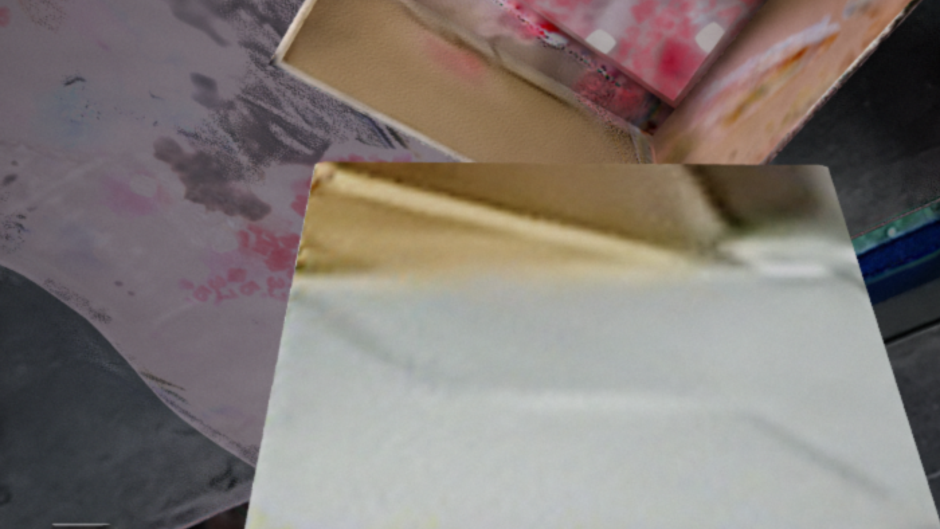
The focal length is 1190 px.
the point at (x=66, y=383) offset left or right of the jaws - Left 15 cm
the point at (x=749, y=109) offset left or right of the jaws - Right 4 cm
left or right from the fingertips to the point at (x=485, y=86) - Left
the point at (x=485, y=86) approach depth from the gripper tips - 17 cm
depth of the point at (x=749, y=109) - 26 cm
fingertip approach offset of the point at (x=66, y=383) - 18 cm
